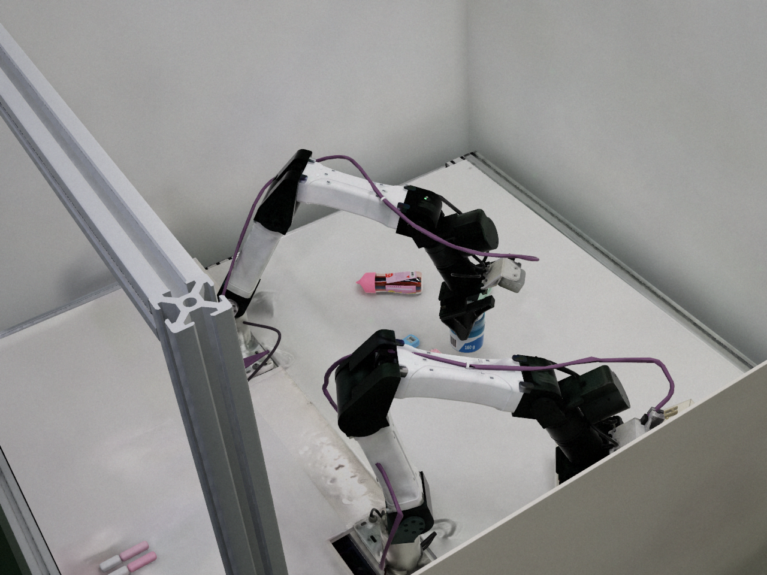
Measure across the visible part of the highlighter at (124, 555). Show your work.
Real size ≈ 8.4 cm
Endpoints: (100, 568), (147, 543)
Size in the image = √((147 - 100)² + (568 - 543)²) = 53 px
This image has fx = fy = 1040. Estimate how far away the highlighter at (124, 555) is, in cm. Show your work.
Depth = focal length · real size / size in the image = 1040 · 8.4 / 53 = 164.8 cm
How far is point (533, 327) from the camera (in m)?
2.09
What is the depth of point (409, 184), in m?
2.48
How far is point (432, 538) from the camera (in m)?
1.71
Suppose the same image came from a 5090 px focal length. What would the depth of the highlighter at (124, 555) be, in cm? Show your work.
Depth = focal length · real size / size in the image = 5090 · 8.4 / 53 = 806.7 cm
